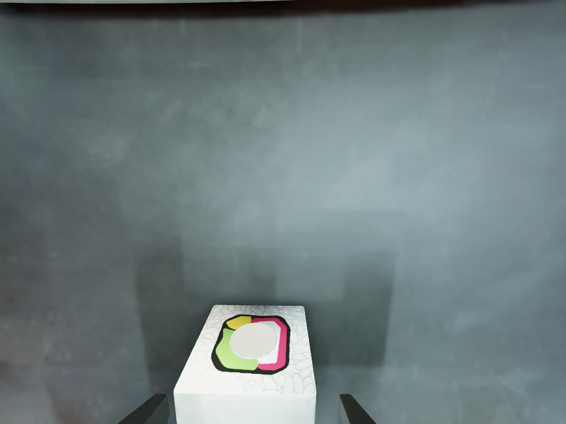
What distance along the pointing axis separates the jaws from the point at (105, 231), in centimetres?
Counting only the direction the gripper points, the point at (105, 231) is ahead of the jaw tips by 2.1 cm.
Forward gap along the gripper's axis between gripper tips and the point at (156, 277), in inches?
In the pointing direction, the distance still to close between the jaws and the point at (156, 277) is 0.8 in.
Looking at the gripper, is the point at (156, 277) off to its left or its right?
With the gripper as reference, the point at (156, 277) sits to the left.
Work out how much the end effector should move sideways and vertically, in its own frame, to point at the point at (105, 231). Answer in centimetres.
The in-plane displacement from the gripper axis to the point at (105, 231) amounts to 5.9 cm to the left and 5.5 cm up.
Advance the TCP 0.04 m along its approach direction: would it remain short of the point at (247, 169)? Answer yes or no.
no
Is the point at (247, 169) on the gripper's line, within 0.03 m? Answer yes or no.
no
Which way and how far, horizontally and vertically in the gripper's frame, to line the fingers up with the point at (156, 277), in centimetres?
To line the gripper up with the point at (156, 277) in its own frame, it should move 4.2 cm to the left and 3.5 cm up.
